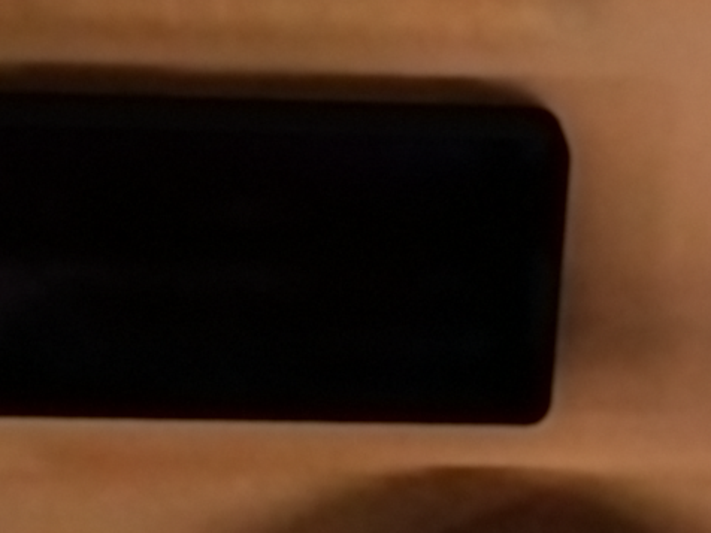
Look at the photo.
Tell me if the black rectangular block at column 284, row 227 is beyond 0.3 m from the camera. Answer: nope
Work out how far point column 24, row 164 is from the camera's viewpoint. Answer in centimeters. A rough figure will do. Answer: 17 cm
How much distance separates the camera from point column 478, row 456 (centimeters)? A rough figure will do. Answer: 21 cm
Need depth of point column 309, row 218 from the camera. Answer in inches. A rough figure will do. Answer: 6 in
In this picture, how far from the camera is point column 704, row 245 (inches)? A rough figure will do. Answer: 7 in
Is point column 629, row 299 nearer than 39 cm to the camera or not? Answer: yep
